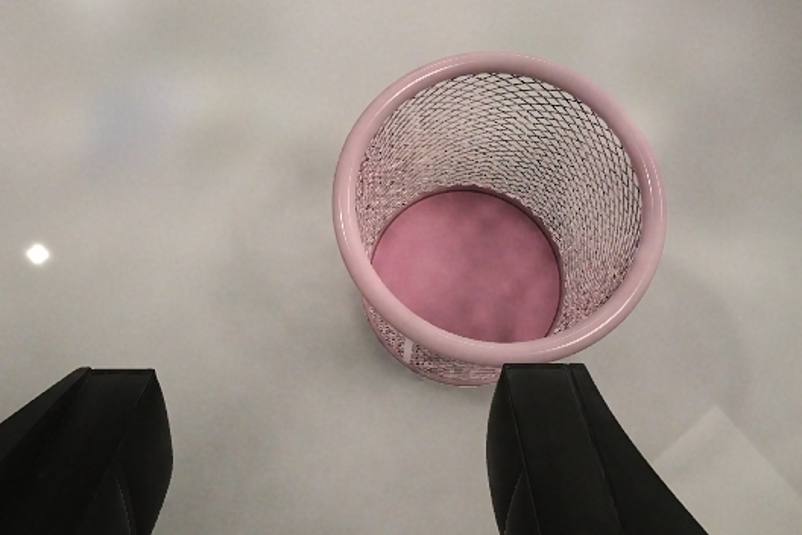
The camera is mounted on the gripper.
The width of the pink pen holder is 9 cm.
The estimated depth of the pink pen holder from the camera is 28 cm.
